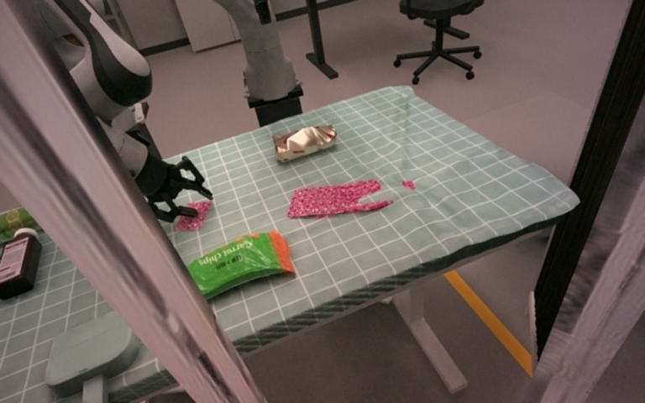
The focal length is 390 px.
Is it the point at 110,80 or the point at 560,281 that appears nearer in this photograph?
the point at 110,80

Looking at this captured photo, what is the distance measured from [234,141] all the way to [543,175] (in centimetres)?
73.0

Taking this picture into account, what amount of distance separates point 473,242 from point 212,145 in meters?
0.70

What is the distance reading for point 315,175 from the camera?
2.832 ft

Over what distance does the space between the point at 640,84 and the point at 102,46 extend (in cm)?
83.6

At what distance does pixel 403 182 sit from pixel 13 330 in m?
0.75

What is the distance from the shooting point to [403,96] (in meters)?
1.09

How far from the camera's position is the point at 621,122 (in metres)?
0.67

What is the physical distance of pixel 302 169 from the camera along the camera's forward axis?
0.89 meters

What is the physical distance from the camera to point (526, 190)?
28.79 inches

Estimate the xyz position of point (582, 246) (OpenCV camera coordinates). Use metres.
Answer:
(0.533, 0.092, 0.797)

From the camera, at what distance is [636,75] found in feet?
2.08

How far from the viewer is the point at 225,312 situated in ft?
2.03

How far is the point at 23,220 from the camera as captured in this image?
82.5 centimetres

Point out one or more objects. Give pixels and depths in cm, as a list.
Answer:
- pink patterned sheet [351, 196]: 78.1 cm
- brown bottle [17, 253]: 74.7 cm
- gold foil bag [294, 144]: 90.0 cm
- light green dustpan [74, 374]: 54.0 cm

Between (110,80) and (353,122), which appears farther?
(353,122)

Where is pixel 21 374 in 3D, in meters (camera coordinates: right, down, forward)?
(-0.456, 0.262, 0.588)
